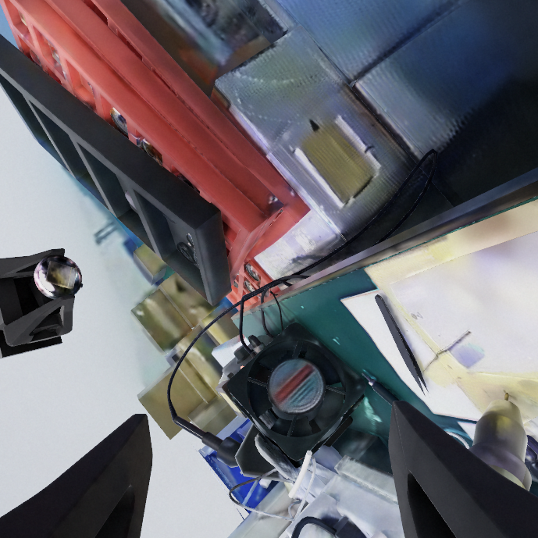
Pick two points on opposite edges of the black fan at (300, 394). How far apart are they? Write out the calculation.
True span ≈ 12.3 cm
Endpoints: (258, 353), (336, 430)
Apparent span = √((336 - 258)² + (430 - 353)²) = 110 px
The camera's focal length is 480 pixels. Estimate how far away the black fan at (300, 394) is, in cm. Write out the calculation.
Distance from the camera = focal length · true span / apparent span = 480 · 12.3 / 110 = 53.7 cm
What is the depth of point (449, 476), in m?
0.074
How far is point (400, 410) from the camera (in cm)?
9.9
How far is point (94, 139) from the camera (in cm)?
67.3
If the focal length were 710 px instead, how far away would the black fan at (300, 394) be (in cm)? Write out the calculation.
Distance from the camera = focal length · true span / apparent span = 710 · 12.3 / 110 = 79.4 cm
